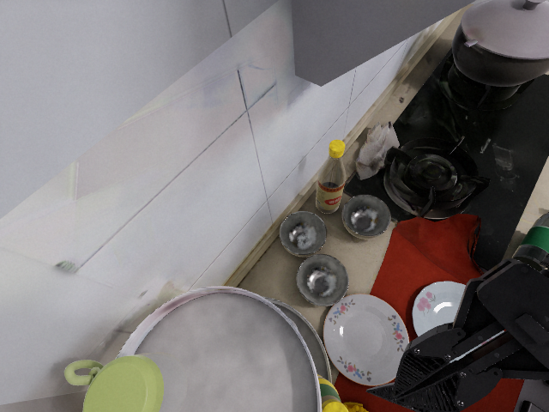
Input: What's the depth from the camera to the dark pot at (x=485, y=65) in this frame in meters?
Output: Maybe 0.73 m.
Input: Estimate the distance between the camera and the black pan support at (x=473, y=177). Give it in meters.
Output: Somewhere near 0.66 m.
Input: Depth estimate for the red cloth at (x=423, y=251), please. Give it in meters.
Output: 0.66 m, roughly.
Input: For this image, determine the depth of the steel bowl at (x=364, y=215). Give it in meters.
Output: The camera is 0.71 m from the steel bowl at (x=364, y=215).
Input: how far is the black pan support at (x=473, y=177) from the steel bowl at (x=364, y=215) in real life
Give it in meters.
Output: Straight line: 0.26 m.
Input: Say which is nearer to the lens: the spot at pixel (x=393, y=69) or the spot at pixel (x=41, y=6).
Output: Going with the spot at pixel (x=41, y=6).
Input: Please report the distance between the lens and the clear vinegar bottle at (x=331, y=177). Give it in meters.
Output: 0.59 m, roughly.
